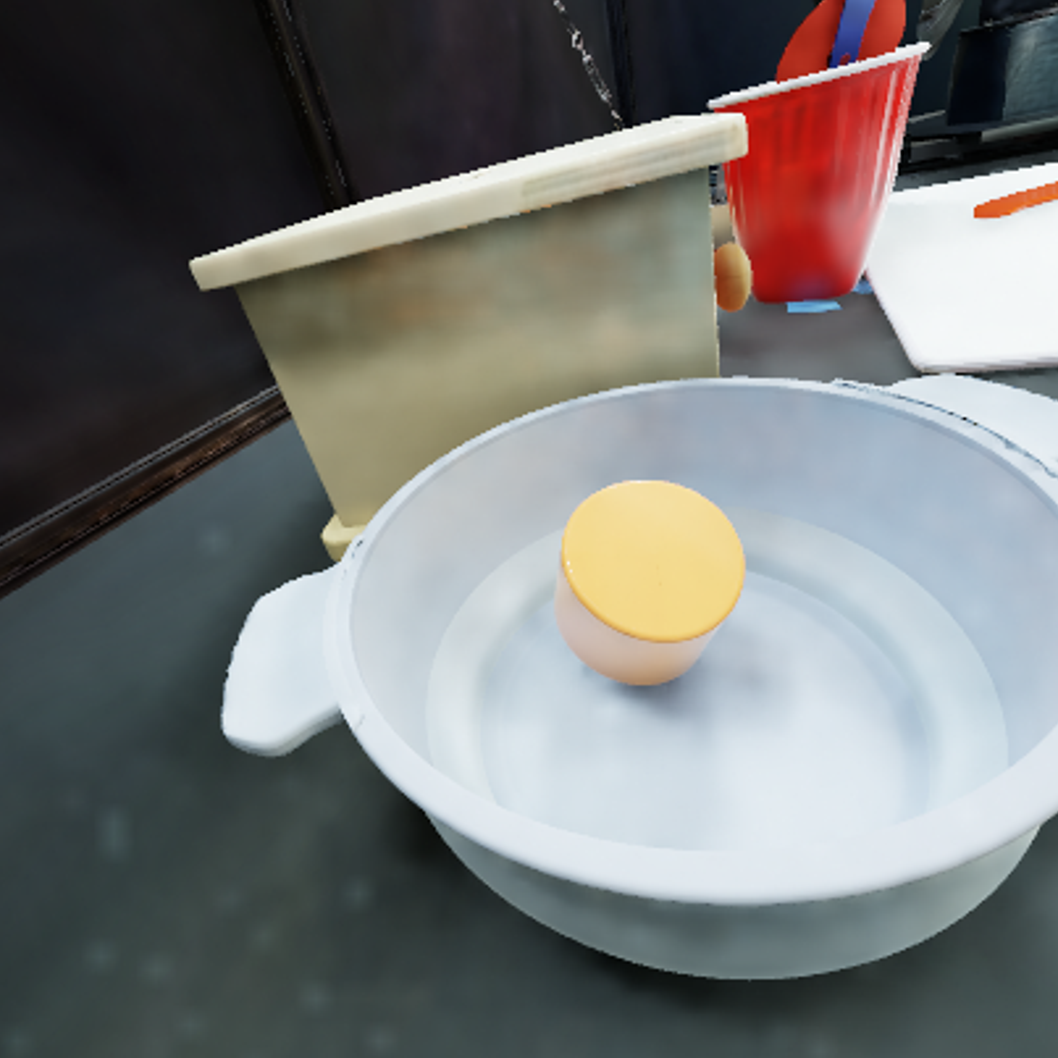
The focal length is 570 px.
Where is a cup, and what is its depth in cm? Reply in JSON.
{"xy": [791, 185], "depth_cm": 29.1}
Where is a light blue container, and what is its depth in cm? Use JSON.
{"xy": [733, 788], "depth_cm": 10.9}
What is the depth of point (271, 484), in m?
0.292
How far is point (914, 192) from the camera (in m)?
0.465
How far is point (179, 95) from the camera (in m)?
0.328
